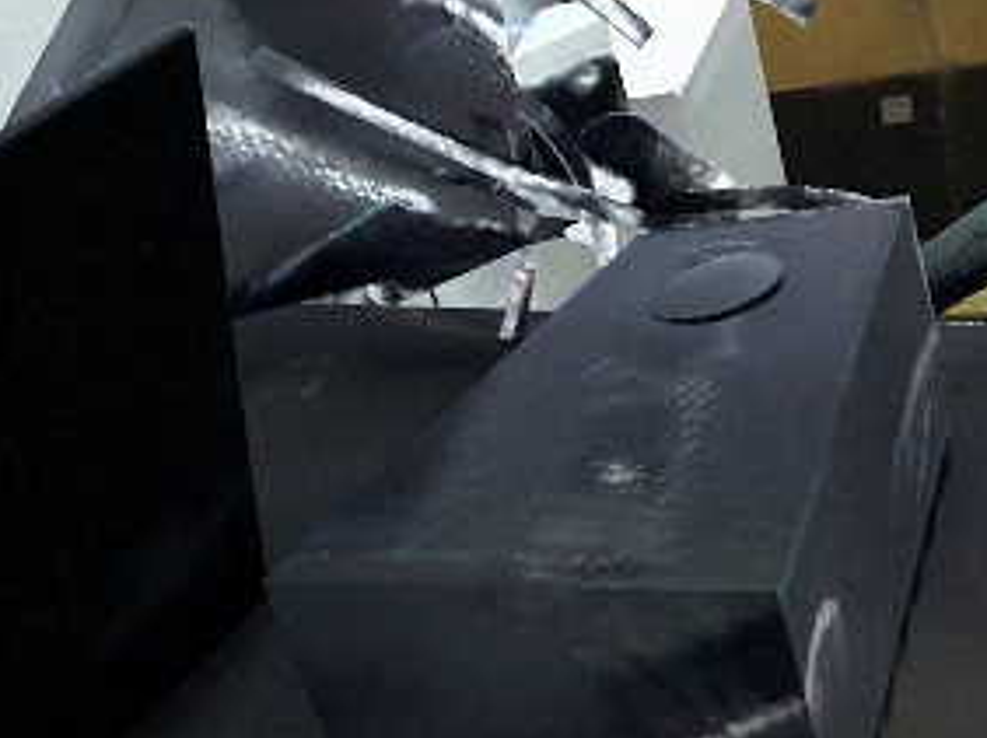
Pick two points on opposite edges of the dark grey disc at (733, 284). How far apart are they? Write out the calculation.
Actual span ≈ 3.9 cm
Opposite edges: (651, 312), (783, 268)
Apparent span = √((783 - 651)² + (312 - 268)²) = 139 px
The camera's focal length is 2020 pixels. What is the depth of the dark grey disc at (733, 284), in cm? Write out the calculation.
Distance = focal length × actual span / apparent span = 2020 × 3.9 / 139 = 56.7 cm
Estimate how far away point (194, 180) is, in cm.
54.2
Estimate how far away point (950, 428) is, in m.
0.634
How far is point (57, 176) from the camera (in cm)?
49.1
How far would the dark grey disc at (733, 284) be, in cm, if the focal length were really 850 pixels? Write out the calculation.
Distance = focal length × actual span / apparent span = 850 × 3.9 / 139 = 23.8 cm
